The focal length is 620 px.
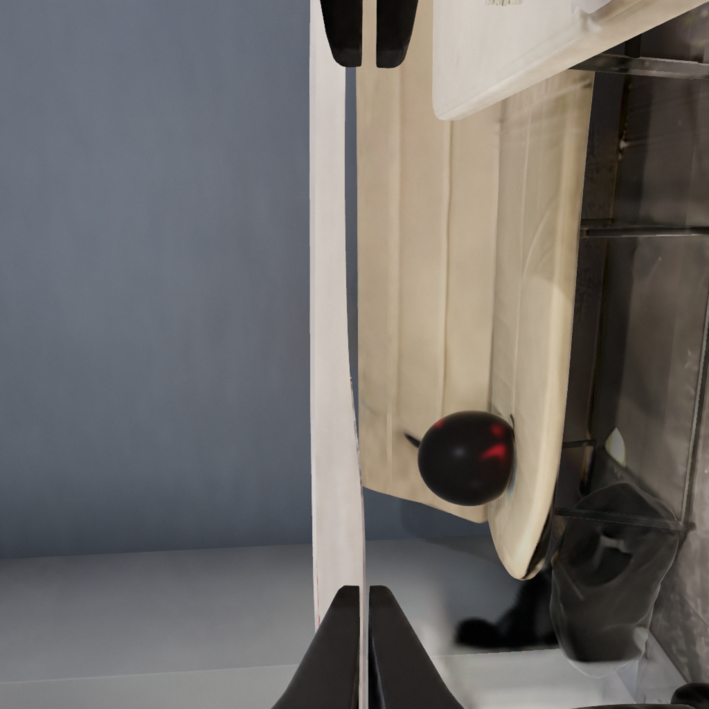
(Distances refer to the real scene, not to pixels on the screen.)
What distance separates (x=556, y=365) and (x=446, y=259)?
2.154ft

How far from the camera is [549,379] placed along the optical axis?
1433mm

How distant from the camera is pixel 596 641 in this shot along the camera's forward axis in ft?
5.67

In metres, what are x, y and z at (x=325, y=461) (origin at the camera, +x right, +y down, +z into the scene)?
(-0.008, 0.031, 0.183)

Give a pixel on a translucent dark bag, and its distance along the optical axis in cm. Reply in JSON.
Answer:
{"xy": [591, 620], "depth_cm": 168.3}

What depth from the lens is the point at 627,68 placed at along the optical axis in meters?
1.01

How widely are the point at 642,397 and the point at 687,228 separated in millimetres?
601

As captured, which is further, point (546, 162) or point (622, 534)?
point (622, 534)

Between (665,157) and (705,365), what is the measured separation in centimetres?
59.2

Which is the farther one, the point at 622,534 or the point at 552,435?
the point at 622,534

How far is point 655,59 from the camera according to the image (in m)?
1.01

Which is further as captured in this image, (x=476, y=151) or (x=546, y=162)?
(x=476, y=151)

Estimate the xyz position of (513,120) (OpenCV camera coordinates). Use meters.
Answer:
(0.417, -0.615, 1.634)

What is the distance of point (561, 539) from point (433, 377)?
632mm

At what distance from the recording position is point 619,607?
1.67m

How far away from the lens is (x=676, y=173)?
5.346 ft

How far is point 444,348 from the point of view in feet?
6.64

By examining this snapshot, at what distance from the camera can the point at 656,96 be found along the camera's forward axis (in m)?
1.71
